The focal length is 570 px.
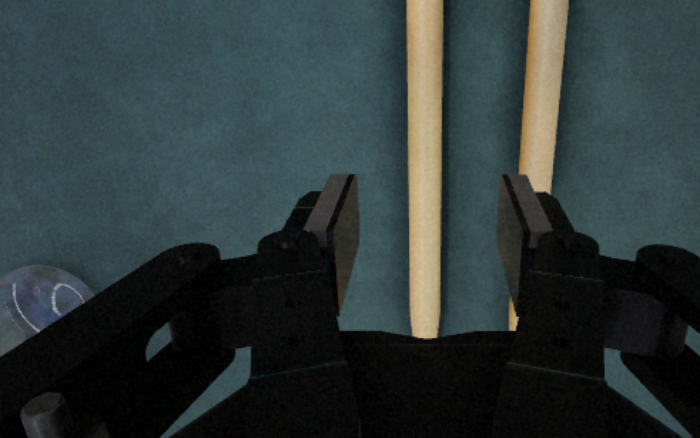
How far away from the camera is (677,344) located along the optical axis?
0.104 meters

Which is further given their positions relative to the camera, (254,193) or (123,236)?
(123,236)

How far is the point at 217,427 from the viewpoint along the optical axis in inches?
2.98

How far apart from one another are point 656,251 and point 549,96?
141 millimetres

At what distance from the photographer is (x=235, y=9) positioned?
0.249 meters

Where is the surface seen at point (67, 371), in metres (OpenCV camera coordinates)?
(-0.039, 0.021, 0.087)

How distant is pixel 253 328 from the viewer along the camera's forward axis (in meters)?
0.084

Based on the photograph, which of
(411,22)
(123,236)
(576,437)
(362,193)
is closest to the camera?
(576,437)

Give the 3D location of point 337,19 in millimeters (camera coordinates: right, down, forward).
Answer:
(-5, -86, 244)

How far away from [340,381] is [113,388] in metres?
0.044

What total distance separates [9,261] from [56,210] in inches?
1.72

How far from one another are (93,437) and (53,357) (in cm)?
1.3

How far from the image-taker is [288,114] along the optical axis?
266 millimetres

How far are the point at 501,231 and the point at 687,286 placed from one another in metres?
0.060

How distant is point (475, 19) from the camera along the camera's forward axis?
0.235 m

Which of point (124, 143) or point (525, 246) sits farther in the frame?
point (124, 143)

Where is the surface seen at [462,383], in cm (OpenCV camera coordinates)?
(1.6, 2.3, 7.9)

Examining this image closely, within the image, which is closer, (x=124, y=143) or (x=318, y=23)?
(x=318, y=23)

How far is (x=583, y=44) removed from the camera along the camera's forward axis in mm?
233

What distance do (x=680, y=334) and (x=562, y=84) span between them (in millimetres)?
165

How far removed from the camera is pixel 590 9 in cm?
22.6

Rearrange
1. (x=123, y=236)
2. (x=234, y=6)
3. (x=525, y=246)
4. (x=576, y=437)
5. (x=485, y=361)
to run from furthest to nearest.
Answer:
(x=123, y=236), (x=234, y=6), (x=525, y=246), (x=485, y=361), (x=576, y=437)

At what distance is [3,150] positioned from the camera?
294mm
